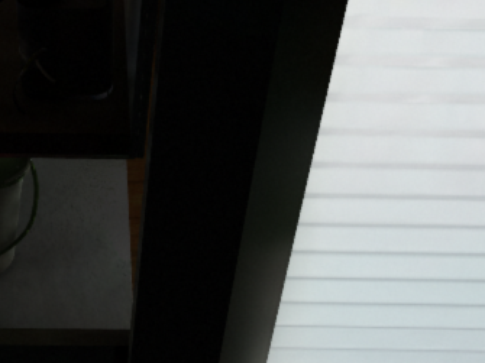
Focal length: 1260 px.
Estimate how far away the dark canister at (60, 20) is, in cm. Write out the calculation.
Physical size: about 11.9 cm
Edges: (17, 20), (114, 20)
Size in the image = 114 - 17 = 97 px
Depth = focal length * physical size / size in the image = 1260 * 11.9 / 97 = 154.6 cm
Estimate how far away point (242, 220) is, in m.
1.509
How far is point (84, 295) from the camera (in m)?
2.087
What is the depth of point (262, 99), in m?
1.370
